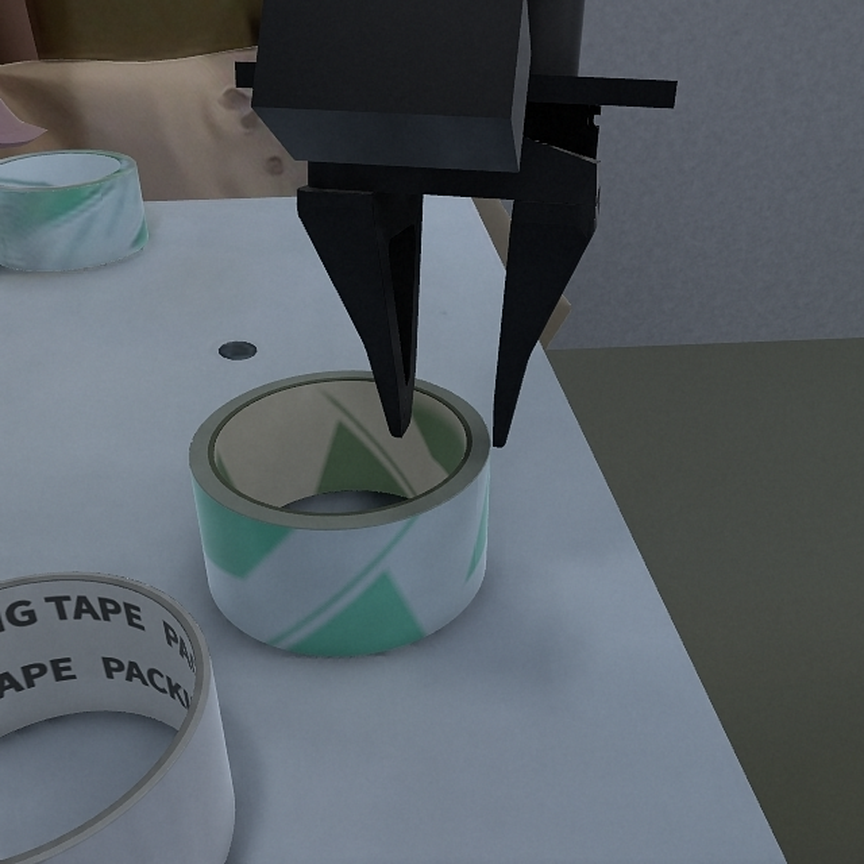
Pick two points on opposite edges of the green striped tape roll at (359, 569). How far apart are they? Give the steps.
Physical span ≈ 8.4 cm
Edge pixels: (197, 513), (488, 513)
Span in the image = 488 - 197 = 291 px
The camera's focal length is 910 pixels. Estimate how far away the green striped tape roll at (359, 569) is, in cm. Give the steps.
Depth = focal length × physical span / span in the image = 910 × 8.4 / 291 = 26.3 cm
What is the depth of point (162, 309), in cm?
47.6
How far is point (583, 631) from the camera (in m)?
0.272
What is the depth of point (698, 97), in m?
1.530
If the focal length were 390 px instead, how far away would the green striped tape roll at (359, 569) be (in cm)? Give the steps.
Depth = focal length × physical span / span in the image = 390 × 8.4 / 291 = 11.3 cm
